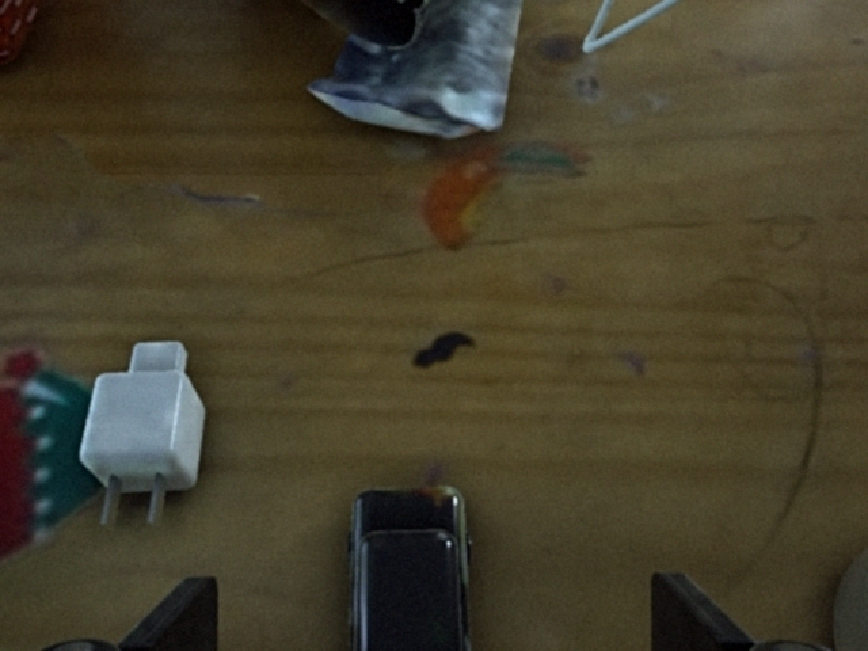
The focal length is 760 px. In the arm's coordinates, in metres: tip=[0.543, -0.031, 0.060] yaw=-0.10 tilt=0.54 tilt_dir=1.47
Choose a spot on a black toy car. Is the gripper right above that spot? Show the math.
Black toy car: at (423, 573)
Spot straight below the gripper: (434, 639)
Gap right in the picture ≈ -0.003 m
Gap up in the picture ≈ 0.016 m
Picture right, in the arm's axes = (cos(yaw), sin(yaw)) = (cos(-0.10), sin(-0.10)) = (0.995, -0.100)
Picture up, in the arm's axes = (-sin(yaw), cos(yaw)) = (0.100, 0.995)
Move = gap right · picture right + gap up · picture up = -0.003 · (0.995, -0.100) + 0.016 · (0.100, 0.995) = (-0.001, 0.016) m
Goal = tip + move = (0.543, -0.031) + (-0.001, 0.016) = (0.542, -0.015) m
Length of the move = √((-0.001)² + 0.016²) = 0.016 m
Lined up (within 0.02 m)? 0.016 < 0.02, so yes
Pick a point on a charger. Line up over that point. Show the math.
Charger: at (130, 407)
Spot straight below the gripper: (434, 639)
Gap right in the picture ≈ -0.084 m
Gap up in the picture ≈ 0.061 m
Picture right, in the arm's axes = (cos(yaw), sin(yaw)) = (cos(-0.10), sin(-0.10)) = (0.995, -0.100)
Picture up, in the arm's axes = (-sin(yaw), cos(yaw)) = (0.100, 0.995)
Move = gap right · picture right + gap up · picture up = -0.084 · (0.995, -0.100) + 0.061 · (0.100, 0.995) = (-0.077, 0.069) m
Goal = tip + move = (0.543, -0.031) + (-0.077, 0.069) = (0.466, 0.038) m
Length of the move = √((-0.077)² + 0.069²) = 0.103 m
Lined up before the move (within 0.02 m)? 0.103 ≥ 0.02, so no
